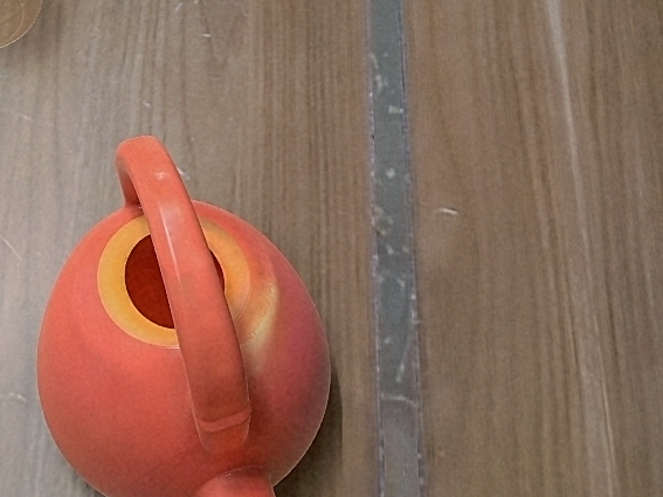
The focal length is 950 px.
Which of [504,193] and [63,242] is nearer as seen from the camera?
[63,242]

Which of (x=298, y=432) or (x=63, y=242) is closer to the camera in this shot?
(x=298, y=432)

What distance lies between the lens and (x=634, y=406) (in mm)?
451

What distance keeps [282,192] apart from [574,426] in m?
0.178

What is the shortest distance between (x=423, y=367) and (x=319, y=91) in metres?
0.155

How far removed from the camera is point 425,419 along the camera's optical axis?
0.435m

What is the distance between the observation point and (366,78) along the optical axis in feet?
1.656

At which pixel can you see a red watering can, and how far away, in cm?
(163, 416), 33.4 cm

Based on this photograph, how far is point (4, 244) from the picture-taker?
1.451ft

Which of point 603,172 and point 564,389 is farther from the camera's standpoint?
point 603,172

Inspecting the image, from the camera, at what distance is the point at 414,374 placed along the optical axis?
1.453ft

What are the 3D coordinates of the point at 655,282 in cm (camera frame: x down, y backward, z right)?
(1.7, -47.8, 16.2)

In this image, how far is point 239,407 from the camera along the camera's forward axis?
31.5 centimetres

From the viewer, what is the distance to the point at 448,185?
48.5 cm

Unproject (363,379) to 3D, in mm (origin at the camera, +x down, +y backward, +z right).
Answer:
(60, -439, 14)

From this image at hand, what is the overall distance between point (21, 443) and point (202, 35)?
0.743 feet

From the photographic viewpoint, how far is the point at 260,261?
364 mm

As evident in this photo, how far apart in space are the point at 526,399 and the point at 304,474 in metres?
0.110
